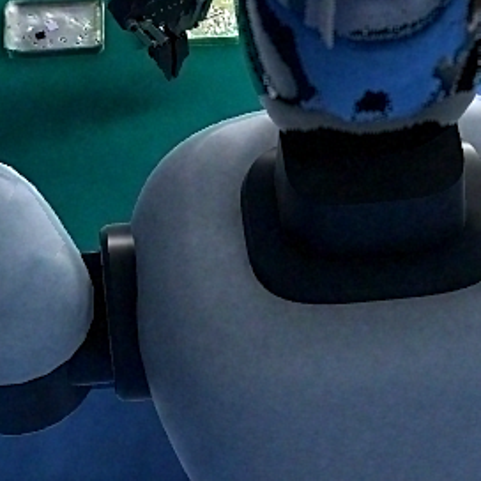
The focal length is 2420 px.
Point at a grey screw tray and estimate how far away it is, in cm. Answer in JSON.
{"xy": [73, 15], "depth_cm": 217.7}
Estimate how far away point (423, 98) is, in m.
1.18
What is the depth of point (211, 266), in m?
1.33
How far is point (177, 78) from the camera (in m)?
2.12
